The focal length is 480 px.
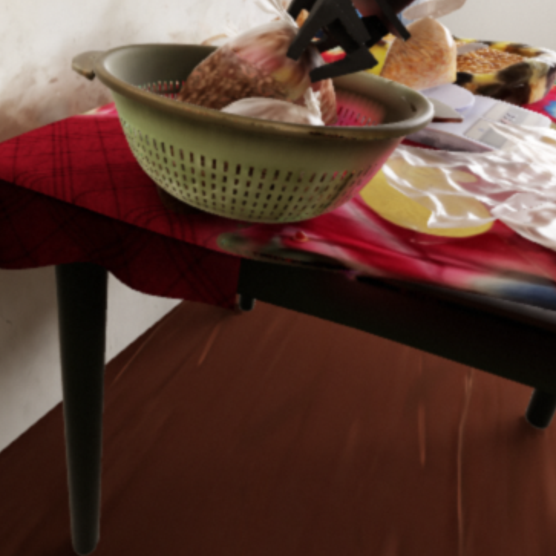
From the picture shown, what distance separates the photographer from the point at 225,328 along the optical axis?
1303 millimetres

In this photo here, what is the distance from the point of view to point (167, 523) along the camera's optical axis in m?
0.932

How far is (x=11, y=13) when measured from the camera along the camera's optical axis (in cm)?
55.4

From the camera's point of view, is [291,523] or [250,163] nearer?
[250,163]

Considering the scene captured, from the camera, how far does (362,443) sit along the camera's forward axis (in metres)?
1.121

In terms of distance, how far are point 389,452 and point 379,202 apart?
0.792 m

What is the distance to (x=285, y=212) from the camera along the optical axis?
1.074ft

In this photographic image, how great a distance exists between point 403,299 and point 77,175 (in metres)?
0.283

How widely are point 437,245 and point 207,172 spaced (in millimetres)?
184

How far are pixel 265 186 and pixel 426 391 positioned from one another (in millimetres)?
1046

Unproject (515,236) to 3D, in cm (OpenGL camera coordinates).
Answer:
(17.5, 4.1, -40.4)

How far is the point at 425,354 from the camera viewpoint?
134.4cm

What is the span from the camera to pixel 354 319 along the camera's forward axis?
35.9cm

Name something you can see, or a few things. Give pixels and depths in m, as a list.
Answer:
- green plastic colander [232, 147]: 0.275 m

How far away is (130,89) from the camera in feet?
0.862

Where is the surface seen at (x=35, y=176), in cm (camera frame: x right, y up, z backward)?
(-21.8, 9.1, -38.8)
